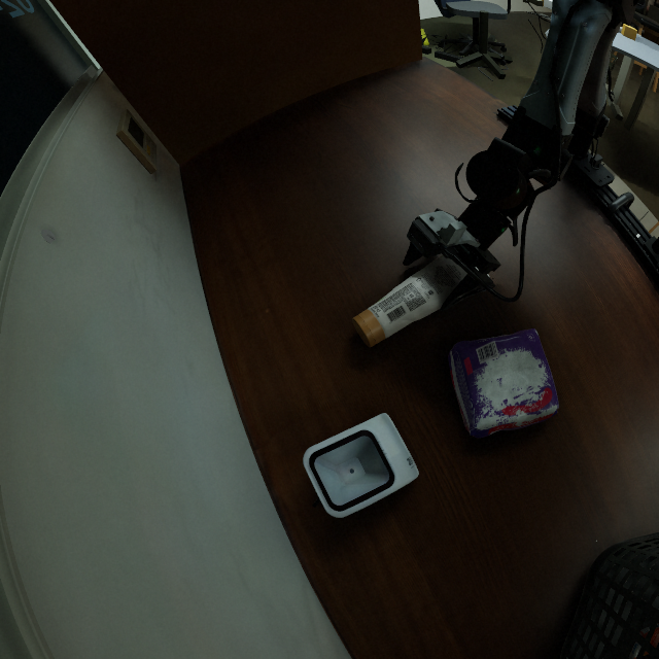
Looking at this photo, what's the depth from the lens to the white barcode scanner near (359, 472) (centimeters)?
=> 36
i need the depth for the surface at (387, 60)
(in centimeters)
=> 68
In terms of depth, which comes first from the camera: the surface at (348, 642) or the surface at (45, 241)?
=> surface at (45, 241)
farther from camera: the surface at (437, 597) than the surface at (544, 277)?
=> No
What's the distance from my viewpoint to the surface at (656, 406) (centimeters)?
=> 30
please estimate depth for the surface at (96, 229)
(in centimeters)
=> 29
